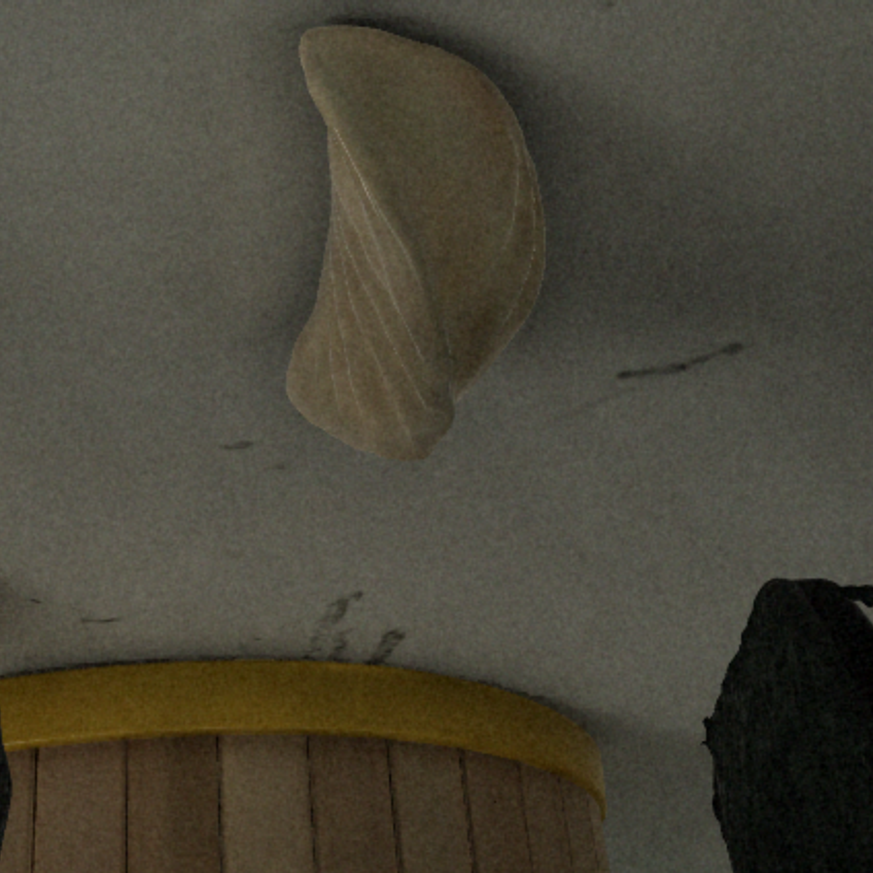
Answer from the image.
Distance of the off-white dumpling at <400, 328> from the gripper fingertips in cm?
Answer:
4.2
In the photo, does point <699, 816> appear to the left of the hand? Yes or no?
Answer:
No
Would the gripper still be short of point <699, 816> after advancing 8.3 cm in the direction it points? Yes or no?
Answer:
Yes
